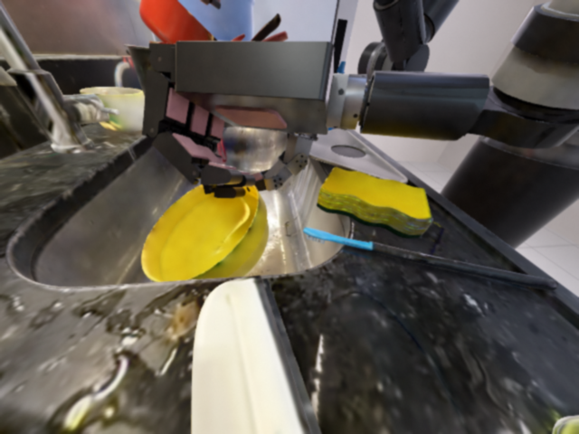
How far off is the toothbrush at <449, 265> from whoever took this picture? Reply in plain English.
The depth is 15.2 centimetres.
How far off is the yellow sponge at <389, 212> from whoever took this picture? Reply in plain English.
The depth is 18.3 centimetres.
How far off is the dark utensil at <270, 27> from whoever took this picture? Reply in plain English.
The depth is 44.8 centimetres.
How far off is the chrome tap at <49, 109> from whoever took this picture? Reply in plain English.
The depth is 23.3 centimetres.
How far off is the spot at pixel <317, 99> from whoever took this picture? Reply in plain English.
The depth is 14.0 centimetres.
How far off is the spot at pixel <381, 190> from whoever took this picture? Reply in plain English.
The depth is 20.6 centimetres.
